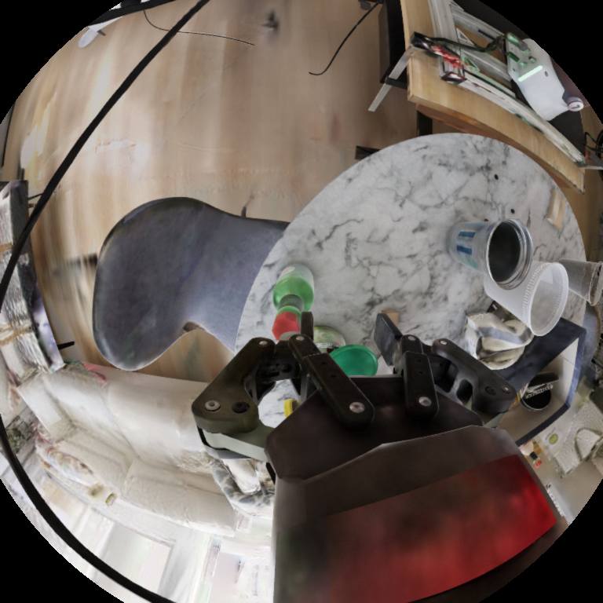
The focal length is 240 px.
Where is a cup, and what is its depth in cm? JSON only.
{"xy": [511, 239], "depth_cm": 24.5}
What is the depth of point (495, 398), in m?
0.072
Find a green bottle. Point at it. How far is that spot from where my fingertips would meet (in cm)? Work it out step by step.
Where the fingertips would meet: pixel (343, 323), depth: about 17.1 cm
Green bottle: pixel (298, 296), depth: about 25.2 cm
Ahead = object depth - fingertip depth = 25.2 - 17.1 = 8.1 cm
Right of the fingertips: about -3.3 cm
Down from the fingertips: about -2.1 cm
Total distance = sqrt(ahead^2 + right^2 + down^2) = sqrt(8.1^2 + (-3.3)^2 + (-2.1)^2) = 9.0 cm
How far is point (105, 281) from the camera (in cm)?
32.4
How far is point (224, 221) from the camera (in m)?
0.581
